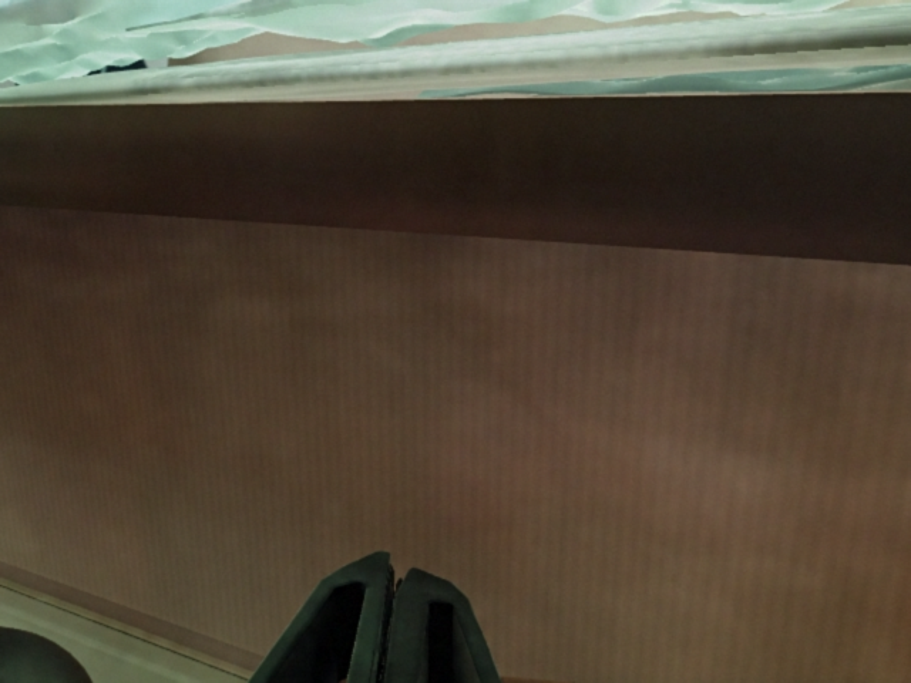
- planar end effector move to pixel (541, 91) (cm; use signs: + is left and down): [-2.0, -6.3]
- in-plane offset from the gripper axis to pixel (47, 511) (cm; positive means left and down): [15.3, 7.9]
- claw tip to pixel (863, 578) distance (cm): 13.0
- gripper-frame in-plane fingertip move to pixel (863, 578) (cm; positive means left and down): [-9.8, 3.9]
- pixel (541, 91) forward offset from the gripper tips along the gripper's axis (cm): 5.0
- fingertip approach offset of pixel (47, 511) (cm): 20.2
